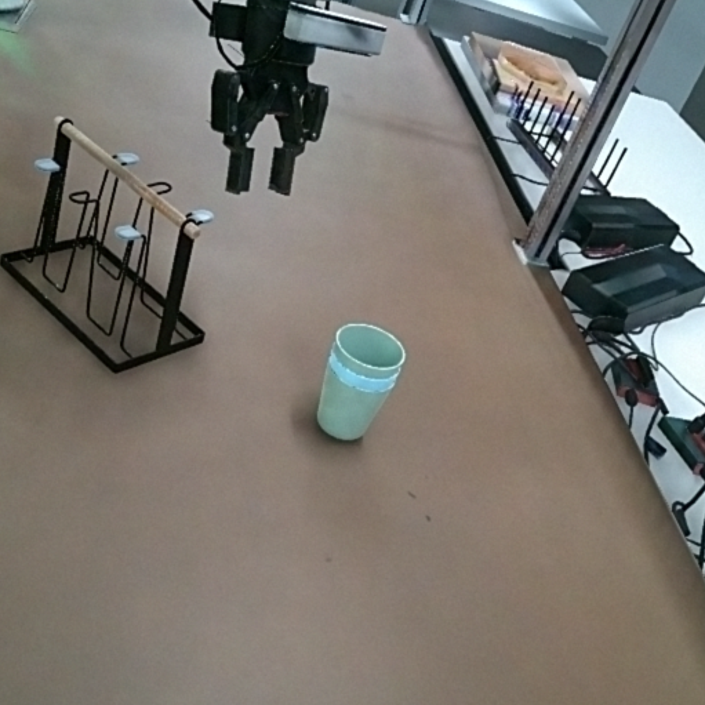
**Does the gap between the lens and the hub located at (640, 369) exceed 3200mm? (yes/no)**
no

**i need the depth for the green cup located at (341, 417)**
approx. 1017mm

**The surface at (162, 393) to the surface at (75, 413), how far?**
approx. 99mm

